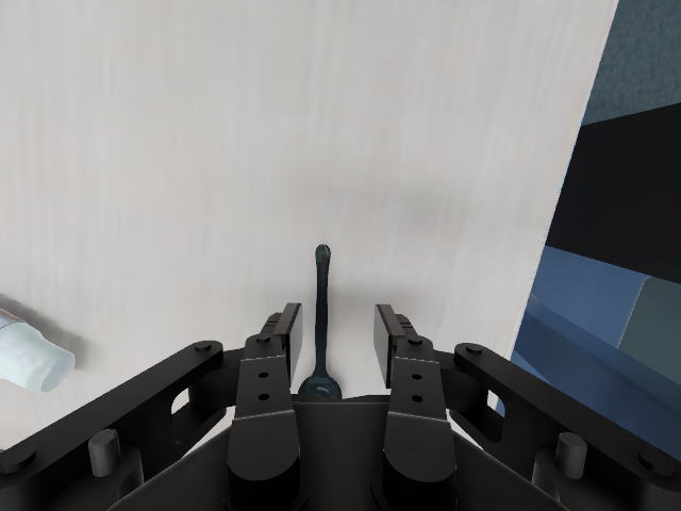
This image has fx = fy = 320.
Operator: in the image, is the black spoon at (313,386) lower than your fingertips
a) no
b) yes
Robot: b)
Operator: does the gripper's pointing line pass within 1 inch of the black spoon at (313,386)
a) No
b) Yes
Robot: a)
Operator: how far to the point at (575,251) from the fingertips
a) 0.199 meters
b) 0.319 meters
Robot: b)
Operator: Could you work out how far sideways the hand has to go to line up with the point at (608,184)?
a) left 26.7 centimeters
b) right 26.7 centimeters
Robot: b)
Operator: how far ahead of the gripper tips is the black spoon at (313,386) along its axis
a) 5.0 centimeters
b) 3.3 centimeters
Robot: a)
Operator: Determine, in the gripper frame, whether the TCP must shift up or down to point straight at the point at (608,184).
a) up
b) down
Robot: a)
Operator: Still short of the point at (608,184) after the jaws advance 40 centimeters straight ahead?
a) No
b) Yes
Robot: a)
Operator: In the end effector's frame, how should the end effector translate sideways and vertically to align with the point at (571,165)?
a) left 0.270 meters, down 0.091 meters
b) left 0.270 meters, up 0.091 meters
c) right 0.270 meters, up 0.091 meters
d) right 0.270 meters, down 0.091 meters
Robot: c)
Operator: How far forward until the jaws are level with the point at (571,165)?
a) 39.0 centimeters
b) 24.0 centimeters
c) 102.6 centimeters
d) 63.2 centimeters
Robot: b)
